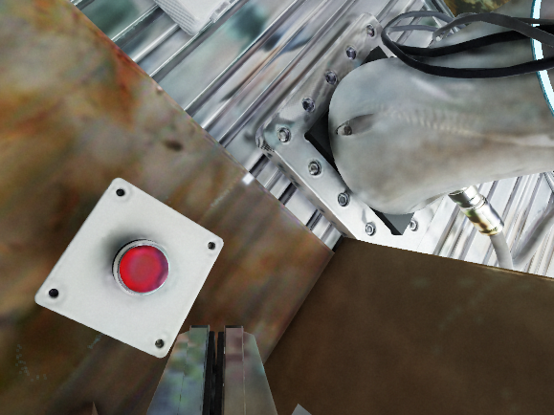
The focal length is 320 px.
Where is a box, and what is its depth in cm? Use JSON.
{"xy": [116, 255], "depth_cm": 16.1}
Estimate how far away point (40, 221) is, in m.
0.23
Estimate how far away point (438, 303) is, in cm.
23.1
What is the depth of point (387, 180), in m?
0.28
